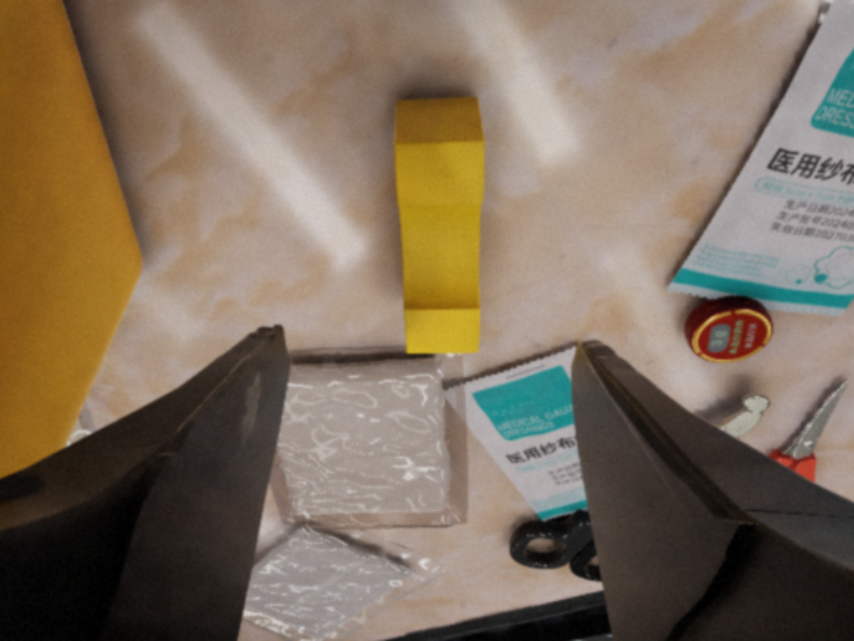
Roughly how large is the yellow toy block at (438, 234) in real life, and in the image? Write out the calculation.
Real size: about 8.0 cm
Edge pixels: (438, 98), (438, 353)
Apparent size = 353 - 98 = 255 px
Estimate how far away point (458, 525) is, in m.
0.325
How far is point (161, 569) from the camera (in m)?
0.087
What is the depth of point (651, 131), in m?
0.197
